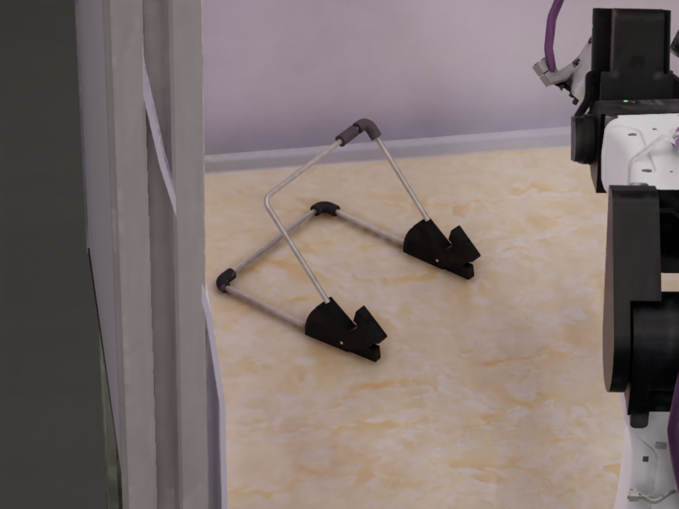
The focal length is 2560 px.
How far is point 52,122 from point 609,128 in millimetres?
2174

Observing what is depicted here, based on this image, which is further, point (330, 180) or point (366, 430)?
point (330, 180)

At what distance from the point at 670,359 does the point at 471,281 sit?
0.717 meters

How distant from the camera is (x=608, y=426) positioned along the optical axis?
2.106 meters

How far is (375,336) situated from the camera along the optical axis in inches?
84.71

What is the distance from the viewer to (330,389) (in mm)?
2138

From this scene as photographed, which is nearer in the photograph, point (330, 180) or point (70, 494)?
point (330, 180)

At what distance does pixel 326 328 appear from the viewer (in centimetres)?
217.8

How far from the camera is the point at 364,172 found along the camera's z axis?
2394mm

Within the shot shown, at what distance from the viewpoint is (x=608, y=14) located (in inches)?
72.54

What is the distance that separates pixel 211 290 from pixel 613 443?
39.0 cm

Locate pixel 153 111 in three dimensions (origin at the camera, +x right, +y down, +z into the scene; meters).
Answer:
(-0.081, -0.062, 1.111)

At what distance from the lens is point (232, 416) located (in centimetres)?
210.8

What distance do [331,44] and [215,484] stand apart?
1.131 meters

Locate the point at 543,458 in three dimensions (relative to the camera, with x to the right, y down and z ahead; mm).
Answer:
(165, 165, 2073)

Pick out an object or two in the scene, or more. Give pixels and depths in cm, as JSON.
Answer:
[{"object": "whiteboard stand", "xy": [355, 339], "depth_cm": 216.4}]

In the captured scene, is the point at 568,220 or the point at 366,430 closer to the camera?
the point at 366,430

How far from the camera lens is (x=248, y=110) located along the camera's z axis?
2.392m
